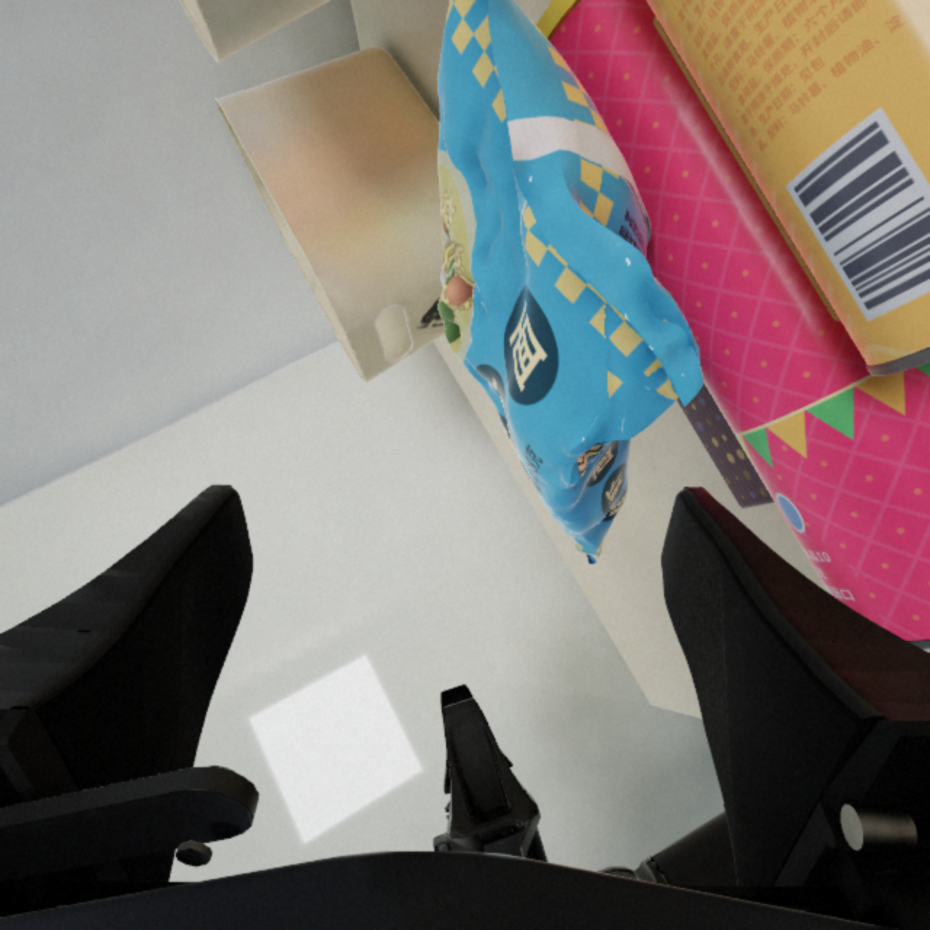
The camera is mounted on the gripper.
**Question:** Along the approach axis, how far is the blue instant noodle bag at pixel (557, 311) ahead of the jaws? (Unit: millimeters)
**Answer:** 47 millimeters

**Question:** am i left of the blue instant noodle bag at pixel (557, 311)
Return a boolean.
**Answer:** true

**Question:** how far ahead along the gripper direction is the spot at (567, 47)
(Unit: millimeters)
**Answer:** 115 millimeters

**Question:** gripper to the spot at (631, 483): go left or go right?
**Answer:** right

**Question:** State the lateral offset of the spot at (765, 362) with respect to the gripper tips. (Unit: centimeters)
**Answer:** 8.4 centimeters right

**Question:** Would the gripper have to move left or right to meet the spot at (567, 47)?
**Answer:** right

